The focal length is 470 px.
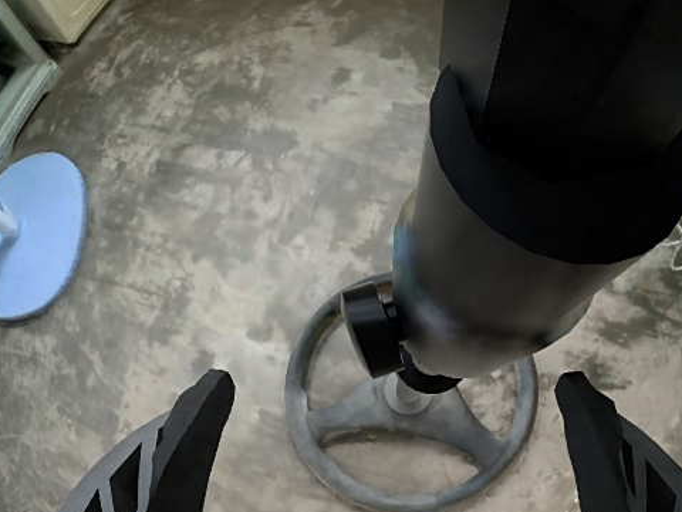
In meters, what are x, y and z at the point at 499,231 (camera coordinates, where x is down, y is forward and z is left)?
(-0.003, 0.055, -0.020)

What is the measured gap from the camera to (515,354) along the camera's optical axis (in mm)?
98

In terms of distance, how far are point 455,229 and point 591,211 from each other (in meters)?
0.02

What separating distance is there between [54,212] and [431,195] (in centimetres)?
112.0

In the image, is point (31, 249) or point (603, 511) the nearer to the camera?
point (603, 511)

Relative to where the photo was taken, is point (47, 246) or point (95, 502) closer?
point (95, 502)

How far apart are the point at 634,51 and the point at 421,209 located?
50 millimetres

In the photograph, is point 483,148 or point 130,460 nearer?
point 483,148

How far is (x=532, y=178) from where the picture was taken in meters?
0.06

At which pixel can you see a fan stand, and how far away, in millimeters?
[598,44], 33 millimeters

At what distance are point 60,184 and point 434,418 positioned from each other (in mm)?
958

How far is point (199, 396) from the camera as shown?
0.325ft

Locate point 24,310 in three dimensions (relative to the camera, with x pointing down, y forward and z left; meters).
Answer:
(0.137, 0.901, 0.721)

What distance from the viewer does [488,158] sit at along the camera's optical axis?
5.9 centimetres

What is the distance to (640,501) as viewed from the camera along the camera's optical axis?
0.07 meters

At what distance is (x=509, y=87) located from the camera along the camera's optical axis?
1.82 inches

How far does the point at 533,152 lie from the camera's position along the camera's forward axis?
5.3cm

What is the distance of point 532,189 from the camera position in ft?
0.19
